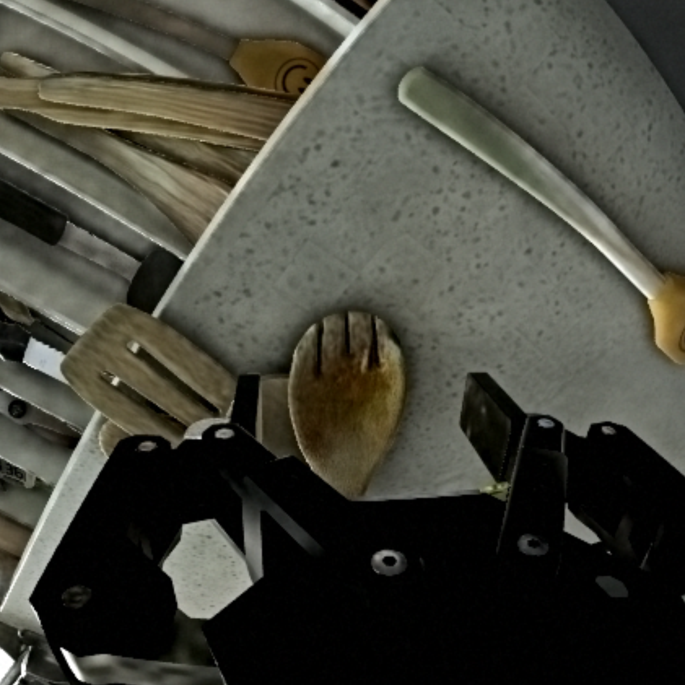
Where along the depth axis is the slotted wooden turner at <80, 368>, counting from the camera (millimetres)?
205
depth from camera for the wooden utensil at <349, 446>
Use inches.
10.0
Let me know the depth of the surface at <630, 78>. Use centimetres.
18.1
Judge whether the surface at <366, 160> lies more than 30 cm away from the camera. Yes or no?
no
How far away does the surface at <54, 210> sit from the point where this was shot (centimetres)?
32.1
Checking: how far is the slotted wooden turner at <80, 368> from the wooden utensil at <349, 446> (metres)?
0.138
